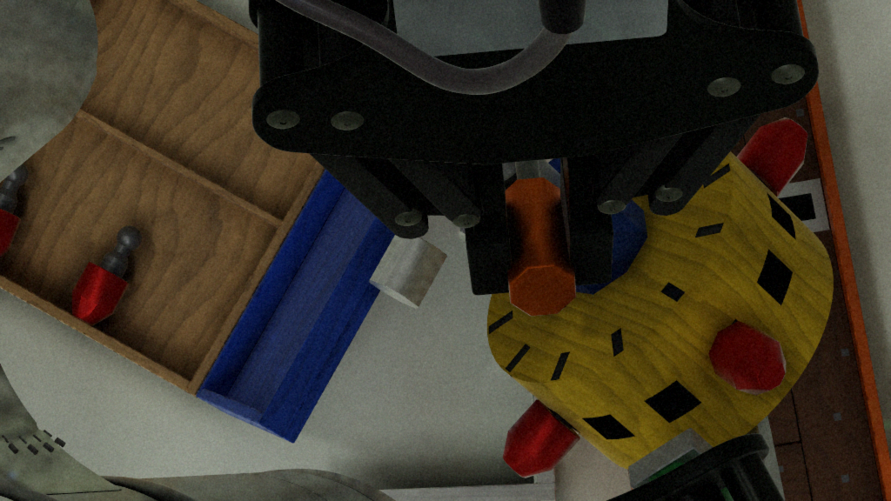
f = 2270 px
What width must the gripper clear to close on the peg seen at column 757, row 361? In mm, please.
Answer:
about 17 mm
